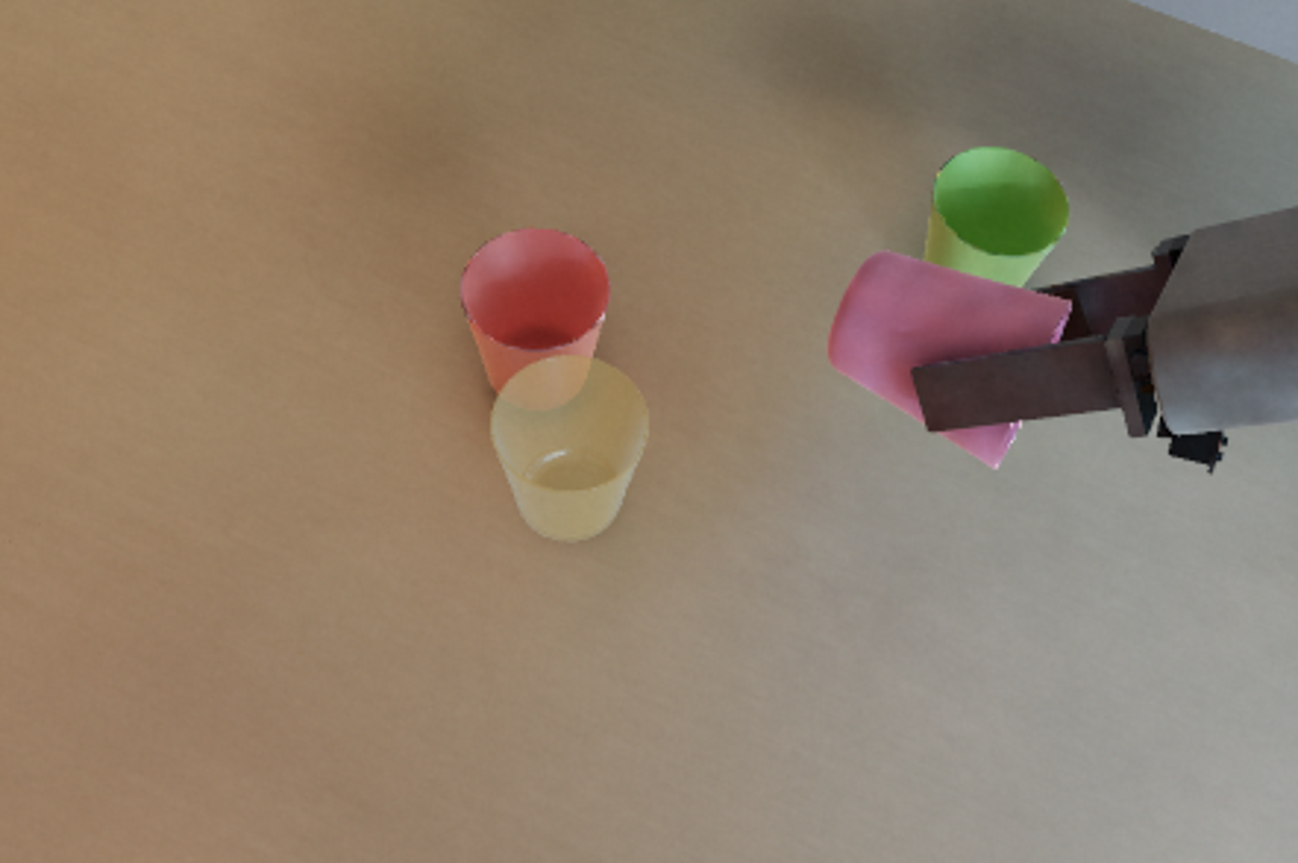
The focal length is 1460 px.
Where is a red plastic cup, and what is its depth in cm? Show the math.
Pixel: (541, 300)
Edge pixels: (469, 324), (607, 272)
Span in pixels = √((607 - 469)² + (324 - 272)²) = 147 px
Actual span ≈ 7.6 cm
Distance from the camera = focal length × actual span / span in pixels = 1460 × 7.6 / 147 = 75.5 cm
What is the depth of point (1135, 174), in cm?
91.8
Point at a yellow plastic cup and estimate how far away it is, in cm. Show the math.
Pixel: (585, 456)
Edge pixels: (528, 524), (597, 358)
Span in pixels = √((597 - 528)² + (524 - 358)²) = 180 px
Actual span ≈ 9.3 cm
Distance from the camera = focal length × actual span / span in pixels = 1460 × 9.3 / 180 = 75.4 cm
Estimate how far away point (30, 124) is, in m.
0.858
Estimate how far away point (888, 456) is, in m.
0.797
